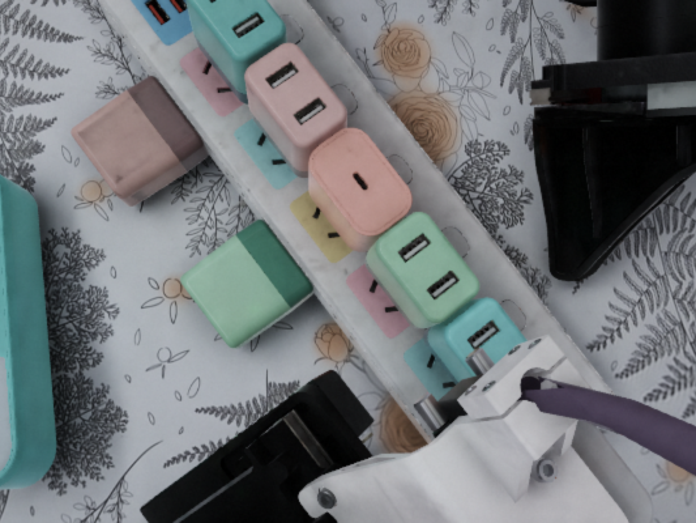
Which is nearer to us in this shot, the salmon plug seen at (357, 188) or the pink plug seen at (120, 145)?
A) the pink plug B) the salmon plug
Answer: B
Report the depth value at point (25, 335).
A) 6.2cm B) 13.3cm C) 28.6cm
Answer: C
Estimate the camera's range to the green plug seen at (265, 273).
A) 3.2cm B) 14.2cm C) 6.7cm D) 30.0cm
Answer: D
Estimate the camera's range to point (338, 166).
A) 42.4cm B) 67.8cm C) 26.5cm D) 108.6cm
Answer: C
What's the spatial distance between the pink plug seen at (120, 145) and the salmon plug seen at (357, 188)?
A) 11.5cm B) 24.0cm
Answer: A
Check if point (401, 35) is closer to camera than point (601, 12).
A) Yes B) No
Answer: B
